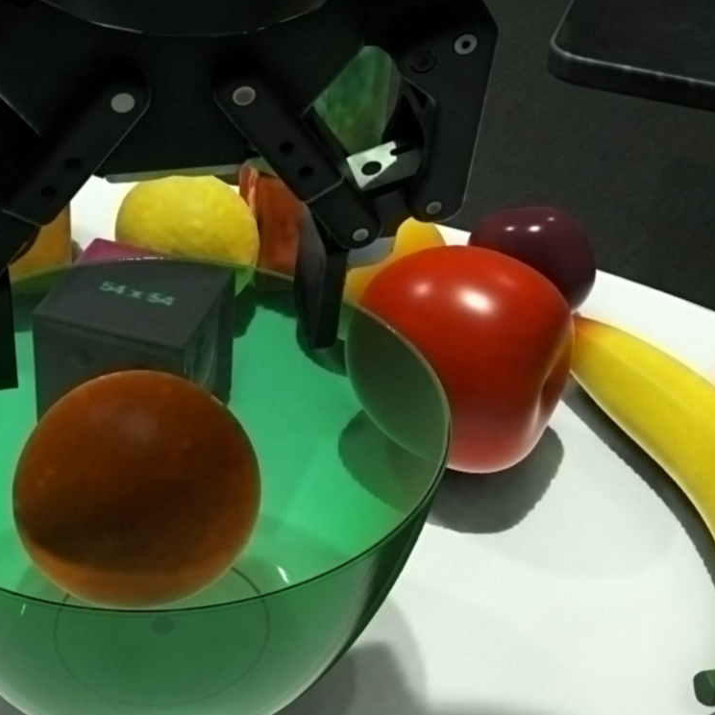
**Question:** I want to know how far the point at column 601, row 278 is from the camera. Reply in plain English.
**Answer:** From the viewpoint of this photo, the point at column 601, row 278 is 602 mm away.

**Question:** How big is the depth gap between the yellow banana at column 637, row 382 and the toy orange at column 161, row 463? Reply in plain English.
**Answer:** Measured from the camera, the yellow banana at column 637, row 382 sits behind the toy orange at column 161, row 463 by 116 mm.

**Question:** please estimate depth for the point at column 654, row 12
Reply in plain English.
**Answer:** Along the camera's viewing axis, the point at column 654, row 12 is 736 mm out.

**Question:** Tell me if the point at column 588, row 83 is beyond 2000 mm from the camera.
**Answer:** Nope.

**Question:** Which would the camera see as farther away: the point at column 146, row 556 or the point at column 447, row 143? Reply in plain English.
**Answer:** For the point at column 146, row 556 versus the point at column 447, row 143, the deeper object is the point at column 146, row 556.

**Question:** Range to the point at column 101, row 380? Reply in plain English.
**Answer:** The distance between the camera and the point at column 101, row 380 comes out to 392 mm.

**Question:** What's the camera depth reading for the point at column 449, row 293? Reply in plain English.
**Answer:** The image puts the point at column 449, row 293 at a depth of 444 mm.

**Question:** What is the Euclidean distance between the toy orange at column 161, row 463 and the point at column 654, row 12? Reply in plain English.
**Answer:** The Euclidean distance from the toy orange at column 161, row 463 to the point at column 654, row 12 measures 474 mm.

